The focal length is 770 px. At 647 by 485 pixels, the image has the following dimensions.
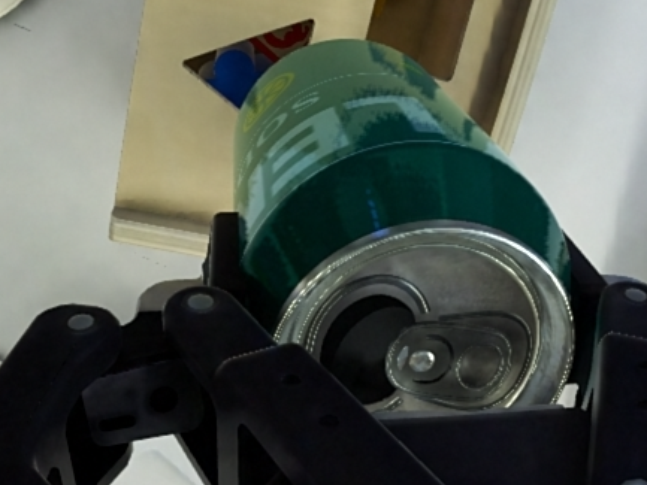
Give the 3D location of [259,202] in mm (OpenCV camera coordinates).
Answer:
(-12, -7, 143)

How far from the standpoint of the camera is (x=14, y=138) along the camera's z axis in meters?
0.400

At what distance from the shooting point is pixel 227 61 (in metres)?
0.341

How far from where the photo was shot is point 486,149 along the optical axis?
0.134 m

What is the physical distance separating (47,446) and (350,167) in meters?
0.066

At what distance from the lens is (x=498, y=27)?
268mm

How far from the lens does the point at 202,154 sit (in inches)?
11.02

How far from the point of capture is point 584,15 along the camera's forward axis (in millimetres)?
398

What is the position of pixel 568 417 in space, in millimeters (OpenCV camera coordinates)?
(33, 24, 100)

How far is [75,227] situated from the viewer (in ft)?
1.403

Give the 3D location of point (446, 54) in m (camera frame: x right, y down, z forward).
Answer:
(0.057, -0.086, 0.343)

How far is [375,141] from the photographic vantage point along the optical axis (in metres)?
0.132

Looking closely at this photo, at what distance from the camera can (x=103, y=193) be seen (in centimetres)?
42.0
